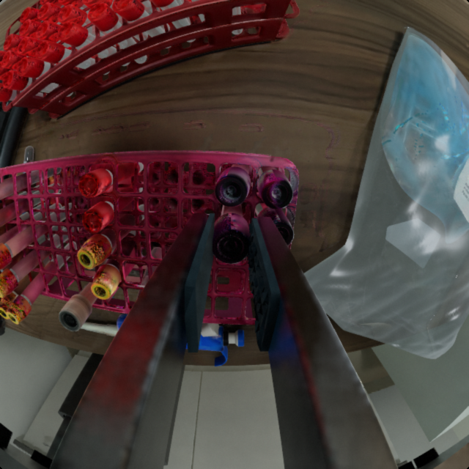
claw tip to the red tube rack at (218,25) distance - 15 centimeters
